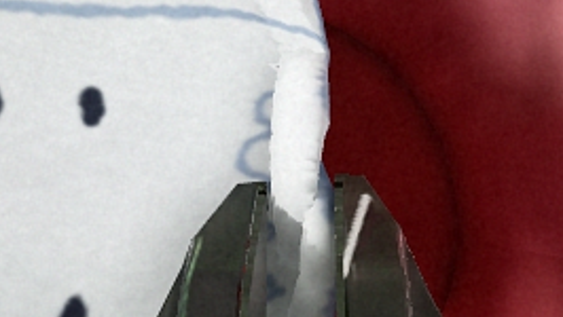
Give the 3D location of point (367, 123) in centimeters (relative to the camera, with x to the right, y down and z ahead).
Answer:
(4.4, -1.8, 41.0)

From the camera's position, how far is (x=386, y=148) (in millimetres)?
411

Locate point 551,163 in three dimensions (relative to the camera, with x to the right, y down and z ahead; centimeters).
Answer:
(11.3, 0.2, 33.2)

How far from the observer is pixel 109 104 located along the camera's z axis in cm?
12.1

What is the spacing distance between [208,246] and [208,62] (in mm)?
35

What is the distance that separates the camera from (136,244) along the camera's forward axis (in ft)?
0.40

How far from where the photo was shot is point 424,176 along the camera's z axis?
0.41m

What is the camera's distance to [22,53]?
0.12 m

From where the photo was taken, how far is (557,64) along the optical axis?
1.006 feet

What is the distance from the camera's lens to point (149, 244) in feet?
0.40

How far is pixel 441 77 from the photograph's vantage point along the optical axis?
15.10 inches

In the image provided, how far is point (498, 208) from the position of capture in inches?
14.79

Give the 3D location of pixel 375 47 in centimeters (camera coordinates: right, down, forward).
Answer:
(4.9, -5.7, 40.9)
